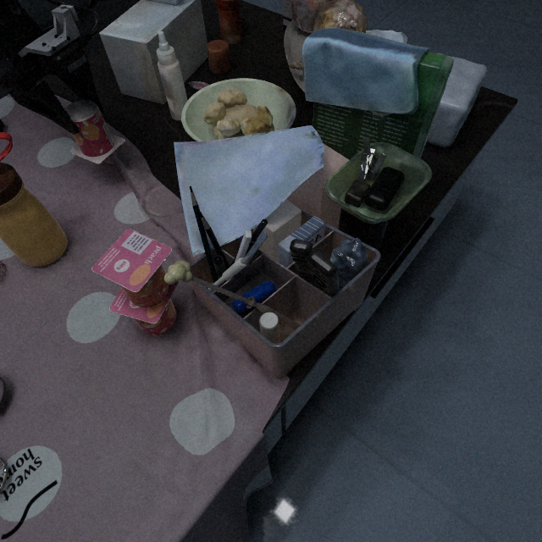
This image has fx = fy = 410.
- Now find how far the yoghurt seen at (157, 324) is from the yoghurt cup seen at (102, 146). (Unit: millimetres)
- 295 millimetres
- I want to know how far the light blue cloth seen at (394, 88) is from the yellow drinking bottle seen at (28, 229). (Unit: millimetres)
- 487 millimetres
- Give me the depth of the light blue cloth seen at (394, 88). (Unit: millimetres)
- 480 millimetres
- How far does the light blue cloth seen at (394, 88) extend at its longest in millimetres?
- 140 millimetres
